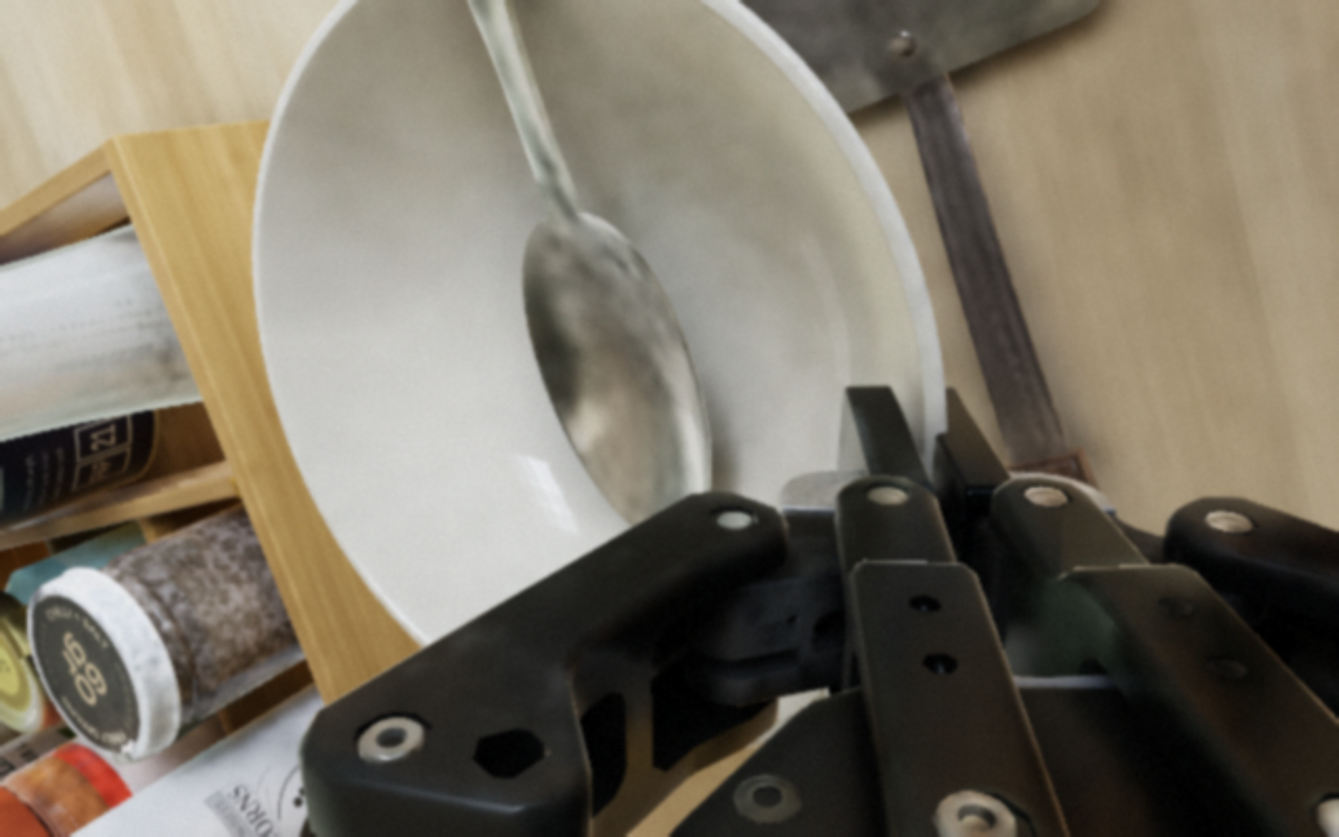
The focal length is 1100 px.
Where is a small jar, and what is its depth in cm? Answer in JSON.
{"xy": [101, 637], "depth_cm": 28.3}
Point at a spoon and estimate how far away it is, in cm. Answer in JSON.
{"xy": [603, 302], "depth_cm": 20.6}
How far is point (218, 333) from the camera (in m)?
0.300
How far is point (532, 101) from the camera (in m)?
0.178
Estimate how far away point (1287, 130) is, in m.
0.193
